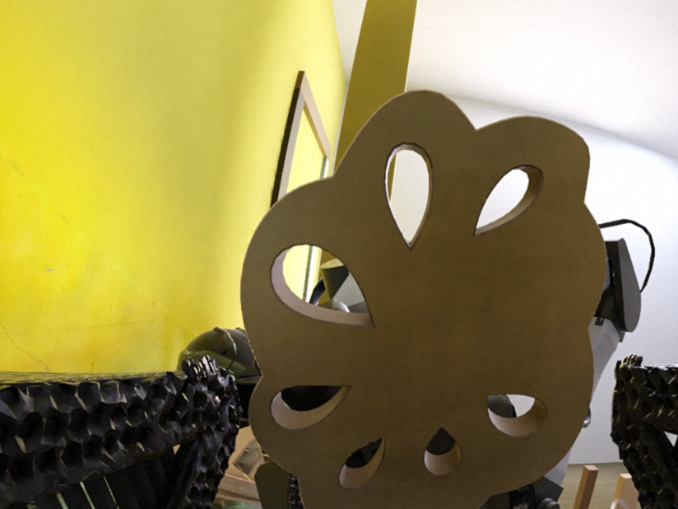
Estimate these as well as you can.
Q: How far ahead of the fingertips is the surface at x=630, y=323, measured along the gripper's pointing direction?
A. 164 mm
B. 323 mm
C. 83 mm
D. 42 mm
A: B
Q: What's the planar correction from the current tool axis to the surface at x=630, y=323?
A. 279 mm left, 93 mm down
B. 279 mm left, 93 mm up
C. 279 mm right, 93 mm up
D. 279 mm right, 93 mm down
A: D
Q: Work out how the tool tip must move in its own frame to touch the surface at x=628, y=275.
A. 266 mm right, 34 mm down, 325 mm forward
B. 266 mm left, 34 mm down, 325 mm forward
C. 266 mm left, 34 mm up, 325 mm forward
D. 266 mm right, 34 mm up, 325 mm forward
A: A
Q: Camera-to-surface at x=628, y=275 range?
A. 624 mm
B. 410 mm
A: B
